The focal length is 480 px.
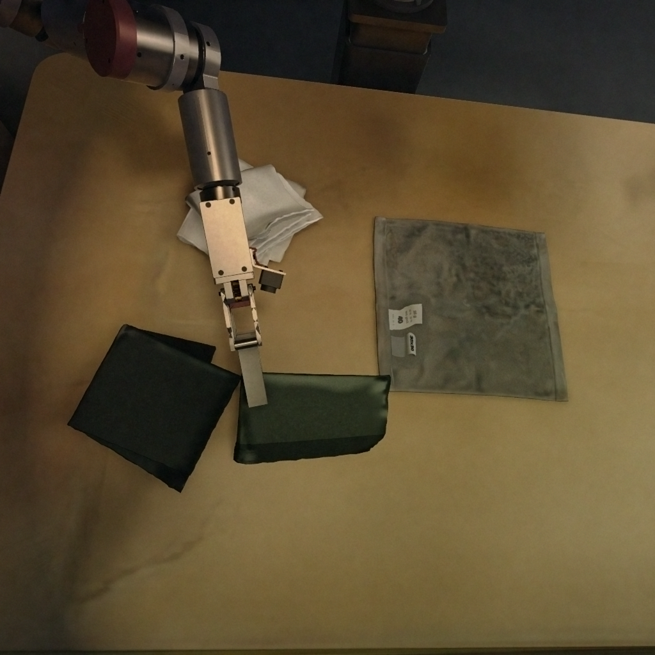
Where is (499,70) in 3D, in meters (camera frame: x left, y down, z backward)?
(-0.707, -1.054, -1.953)

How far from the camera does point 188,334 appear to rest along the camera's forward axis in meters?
0.705

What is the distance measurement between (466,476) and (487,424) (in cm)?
8.5

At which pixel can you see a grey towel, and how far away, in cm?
(446, 288), 77.9 cm

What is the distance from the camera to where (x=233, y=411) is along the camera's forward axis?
0.679 metres

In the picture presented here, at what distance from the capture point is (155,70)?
0.435m

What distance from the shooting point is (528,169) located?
0.879 metres

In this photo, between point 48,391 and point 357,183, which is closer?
point 48,391

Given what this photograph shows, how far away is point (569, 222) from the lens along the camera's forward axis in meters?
0.854

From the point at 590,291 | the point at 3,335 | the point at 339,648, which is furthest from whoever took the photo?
the point at 590,291

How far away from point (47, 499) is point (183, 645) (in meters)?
0.253

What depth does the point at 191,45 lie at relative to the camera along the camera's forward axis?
17.53 inches

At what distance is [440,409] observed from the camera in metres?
0.718

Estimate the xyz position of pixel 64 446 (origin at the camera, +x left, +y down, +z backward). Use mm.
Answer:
(352, 160, -637)

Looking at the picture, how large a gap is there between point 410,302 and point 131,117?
1.854 feet

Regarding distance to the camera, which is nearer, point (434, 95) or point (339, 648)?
point (339, 648)

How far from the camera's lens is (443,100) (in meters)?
0.904

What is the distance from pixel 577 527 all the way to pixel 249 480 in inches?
18.81

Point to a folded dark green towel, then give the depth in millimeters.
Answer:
[310,410], 530 millimeters
